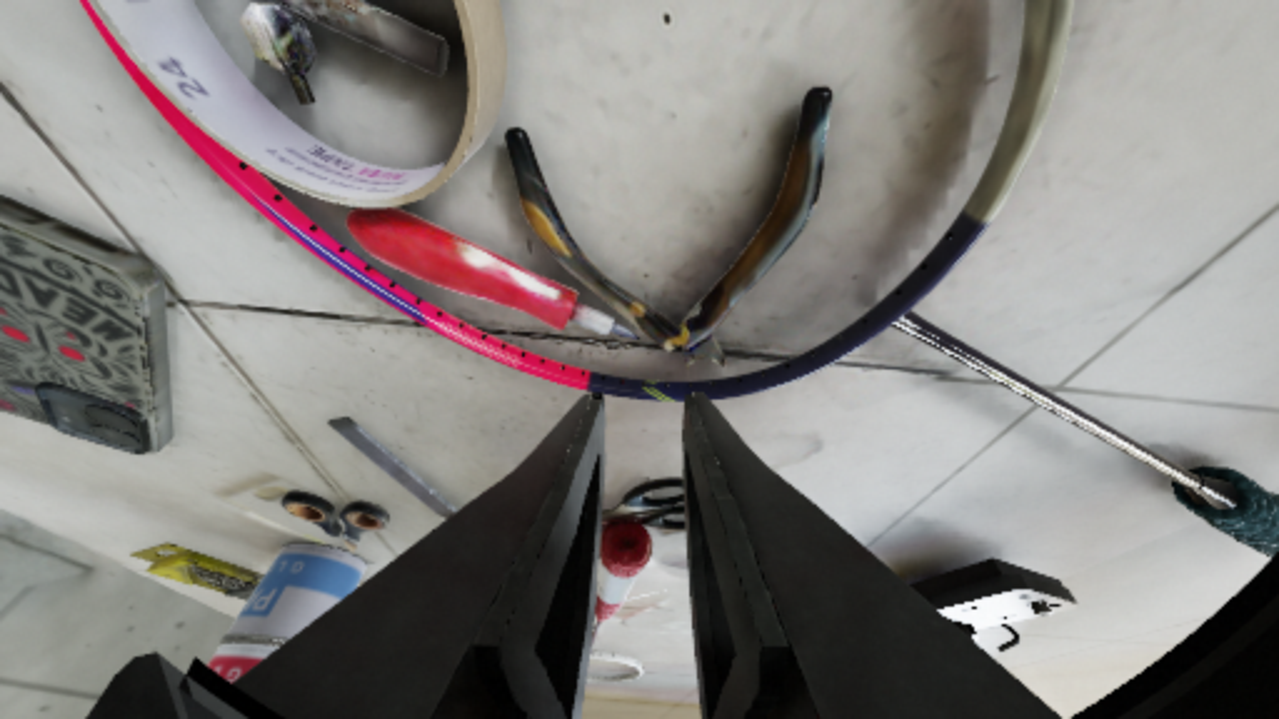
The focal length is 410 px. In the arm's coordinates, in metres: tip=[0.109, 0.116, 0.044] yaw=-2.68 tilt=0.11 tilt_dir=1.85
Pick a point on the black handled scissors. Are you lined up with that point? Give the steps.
Black handled scissors: at (653, 515)
Where the gripper would land: (649, 263)
Offset right in the image: about 0.001 m
Offset up in the image: about -0.198 m
Image right, in the arm's axes = (cos(yaw), sin(yaw)) = (cos(-2.68), sin(-2.68)) = (-0.895, -0.445)
Image up, in the arm's axes = (-sin(yaw), cos(yaw)) = (0.445, -0.895)
Move = offset right * image right + offset up * image up = 0.001 * (-0.895, -0.445) + (-0.198) * (0.445, -0.895) = (-0.089, 0.177) m
Target = tip + move = (0.109, 0.116) + (-0.089, 0.177) = (0.020, 0.293) m
Distance to move = sqrt((-0.089)^2 + 0.177^2) = 0.198 m
Lined up (within 0.02 m)? 0.198 >= 0.02, so no
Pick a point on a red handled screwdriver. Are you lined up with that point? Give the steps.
Red handled screwdriver: at (380, 228)
Where the gripper would land: (649, 263)
Offset right in the image: about -0.086 m
Offset up in the image: about 0.023 m
Image right, in the arm's axes = (cos(yaw), sin(yaw)) = (cos(-2.68), sin(-2.68)) = (-0.895, -0.445)
Image up, in the arm's axes = (-sin(yaw), cos(yaw)) = (0.445, -0.895)
Move = offset right * image right + offset up * image up = -0.086 * (-0.895, -0.445) + 0.023 * (0.445, -0.895) = (0.087, 0.018) m
Target = tip + move = (0.109, 0.116) + (0.087, 0.018) = (0.196, 0.134) m
Distance to move = sqrt(0.087^2 + 0.018^2) = 0.089 m
Lined up (within 0.02 m)? 0.089 >= 0.02, so no
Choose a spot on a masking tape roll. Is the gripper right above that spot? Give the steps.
Masking tape roll: at (298, 161)
Where the gripper would land: (649, 263)
Offset right in the image: about -0.102 m
Offset up in the image: about 0.043 m
Image right, in the arm's axes = (cos(yaw), sin(yaw)) = (cos(-2.68), sin(-2.68)) = (-0.895, -0.445)
Image up, in the arm's axes = (-sin(yaw), cos(yaw)) = (0.445, -0.895)
Move = offset right * image right + offset up * image up = -0.102 * (-0.895, -0.445) + 0.043 * (0.445, -0.895) = (0.110, 0.007) m
Target = tip + move = (0.109, 0.116) + (0.110, 0.007) = (0.219, 0.123) m
Distance to move = sqrt(0.110^2 + 0.007^2) = 0.110 m
Lined up (within 0.02 m)? 0.110 >= 0.02, so no
